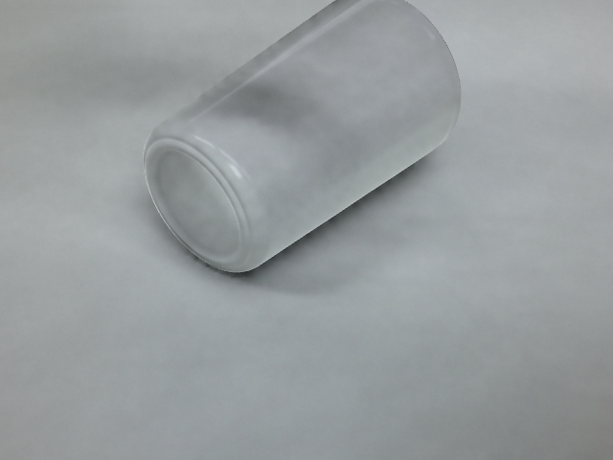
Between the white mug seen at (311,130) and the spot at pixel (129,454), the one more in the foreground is the spot at pixel (129,454).
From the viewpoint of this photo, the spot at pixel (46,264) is 39.6 cm away.
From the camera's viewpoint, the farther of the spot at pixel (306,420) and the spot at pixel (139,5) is the spot at pixel (139,5).
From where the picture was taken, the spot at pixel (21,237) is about 41.4 cm away.
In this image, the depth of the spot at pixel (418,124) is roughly 39.5 cm.
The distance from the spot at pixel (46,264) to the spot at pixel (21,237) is 2.7 cm.
